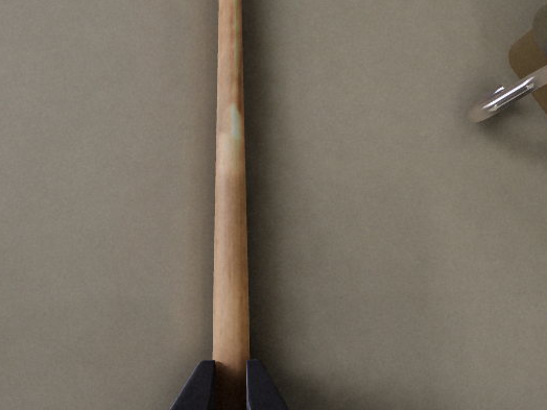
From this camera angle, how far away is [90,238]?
10.7cm

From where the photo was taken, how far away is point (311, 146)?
12.0 centimetres

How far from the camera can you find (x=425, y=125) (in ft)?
0.414

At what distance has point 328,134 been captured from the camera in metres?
0.121

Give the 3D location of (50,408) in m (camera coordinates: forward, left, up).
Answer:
(0.103, 0.045, -0.041)

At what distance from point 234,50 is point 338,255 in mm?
52

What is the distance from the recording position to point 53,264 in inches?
4.14

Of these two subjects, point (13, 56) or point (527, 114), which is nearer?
point (13, 56)

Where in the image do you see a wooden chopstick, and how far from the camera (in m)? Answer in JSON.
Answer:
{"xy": [226, 328], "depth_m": 0.104}

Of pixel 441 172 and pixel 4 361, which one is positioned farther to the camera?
pixel 441 172

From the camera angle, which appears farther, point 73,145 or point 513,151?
point 513,151

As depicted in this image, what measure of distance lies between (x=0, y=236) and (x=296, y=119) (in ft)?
0.230

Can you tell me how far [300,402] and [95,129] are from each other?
0.075 m

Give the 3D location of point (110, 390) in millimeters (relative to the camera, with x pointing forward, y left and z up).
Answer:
(106, 34, -38)

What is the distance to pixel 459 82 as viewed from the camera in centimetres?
12.9

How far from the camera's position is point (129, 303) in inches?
4.25

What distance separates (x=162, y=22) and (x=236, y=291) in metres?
0.064

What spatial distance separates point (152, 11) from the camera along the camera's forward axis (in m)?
0.115
